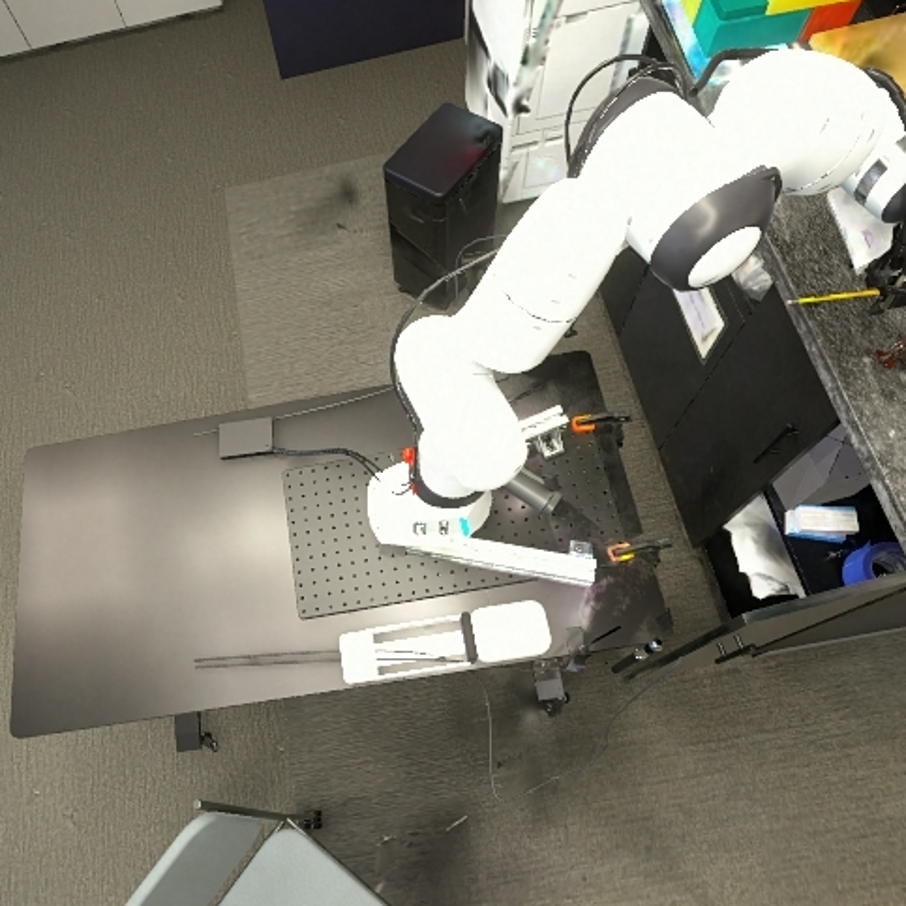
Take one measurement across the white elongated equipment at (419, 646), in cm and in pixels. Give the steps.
Physical size ≈ 35.6 cm
Endpoints: (341, 659), (547, 625)
Size in the image = √((547 - 341)² + (659 - 625)²) = 209 px
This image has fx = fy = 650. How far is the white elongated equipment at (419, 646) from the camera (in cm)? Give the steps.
Distance = focal length · physical size / size in the image = 650 · 35.6 / 209 = 110.7 cm
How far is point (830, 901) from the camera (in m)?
1.599
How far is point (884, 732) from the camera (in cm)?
170.7
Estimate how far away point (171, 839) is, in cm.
181.8
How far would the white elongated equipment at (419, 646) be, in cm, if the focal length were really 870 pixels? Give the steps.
Distance = focal length · physical size / size in the image = 870 · 35.6 / 209 = 148.2 cm
